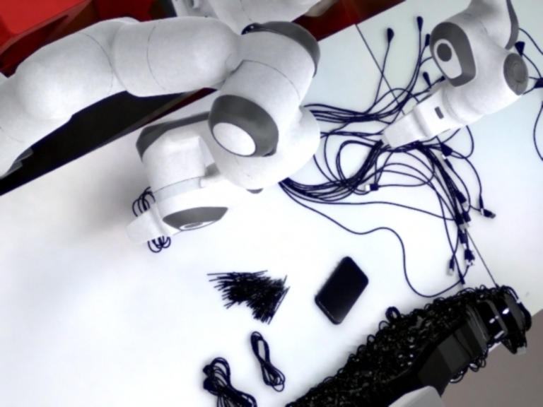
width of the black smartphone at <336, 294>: 0.08 metres
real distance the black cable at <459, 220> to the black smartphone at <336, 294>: 0.41 metres
